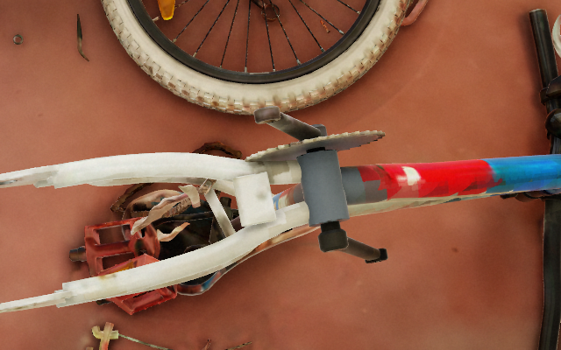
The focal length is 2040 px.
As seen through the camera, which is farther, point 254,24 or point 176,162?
point 254,24

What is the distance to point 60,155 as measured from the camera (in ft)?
7.88

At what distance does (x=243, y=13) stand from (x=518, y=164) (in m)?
0.45

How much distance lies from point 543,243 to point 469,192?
30.0 centimetres

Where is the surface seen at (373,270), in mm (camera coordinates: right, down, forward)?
(110, 113, 2400)

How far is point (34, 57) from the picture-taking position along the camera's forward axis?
7.947 ft

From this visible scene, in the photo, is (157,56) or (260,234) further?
(157,56)

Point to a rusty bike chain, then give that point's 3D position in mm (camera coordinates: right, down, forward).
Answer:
[219,145], at (-72, -35, 2406)

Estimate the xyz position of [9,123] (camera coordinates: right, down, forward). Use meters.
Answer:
(-0.319, -0.060, 2.405)

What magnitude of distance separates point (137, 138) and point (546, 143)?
48.8cm

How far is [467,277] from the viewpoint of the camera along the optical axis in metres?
2.40

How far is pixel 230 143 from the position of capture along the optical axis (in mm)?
2418

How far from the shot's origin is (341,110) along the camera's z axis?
7.986 ft

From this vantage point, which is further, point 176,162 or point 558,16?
point 558,16

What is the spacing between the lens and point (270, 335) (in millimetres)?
2377

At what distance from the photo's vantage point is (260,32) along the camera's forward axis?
8.026 feet

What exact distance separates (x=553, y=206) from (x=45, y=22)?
63.8 cm

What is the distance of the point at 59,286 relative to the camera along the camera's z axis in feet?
7.78
